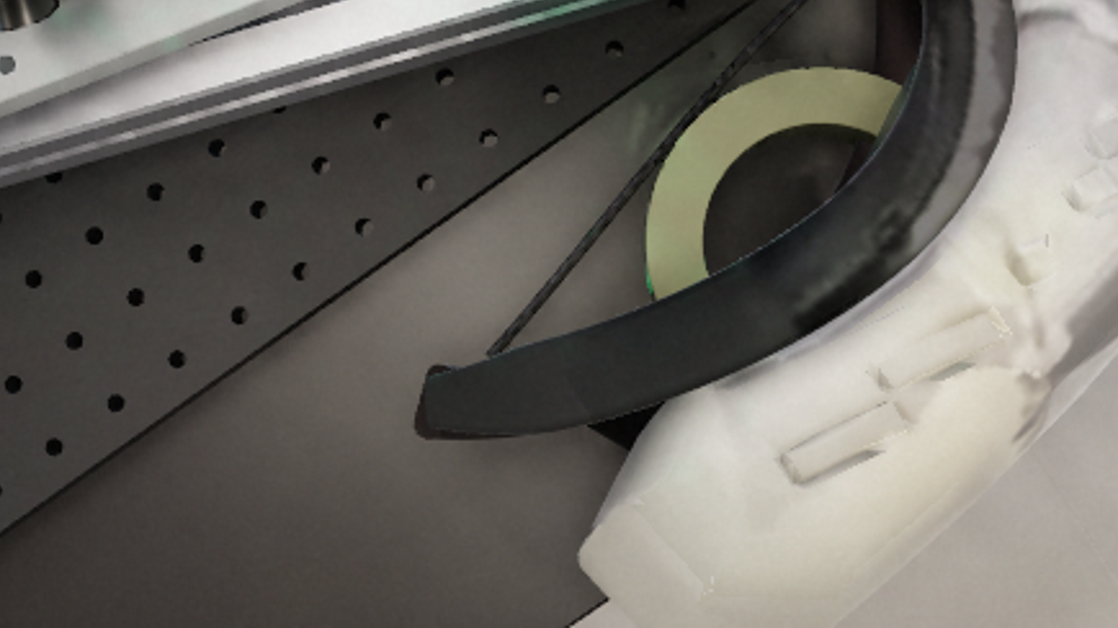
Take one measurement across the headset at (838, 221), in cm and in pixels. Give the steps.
True size ≈ 13.6 cm
Edges: (716, 100), (1047, 429)
Size in the image = √((1047 − 716)² + (429 − 100)²) = 467 px
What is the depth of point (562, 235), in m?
0.382
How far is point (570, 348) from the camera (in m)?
0.296
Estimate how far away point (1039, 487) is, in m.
1.066
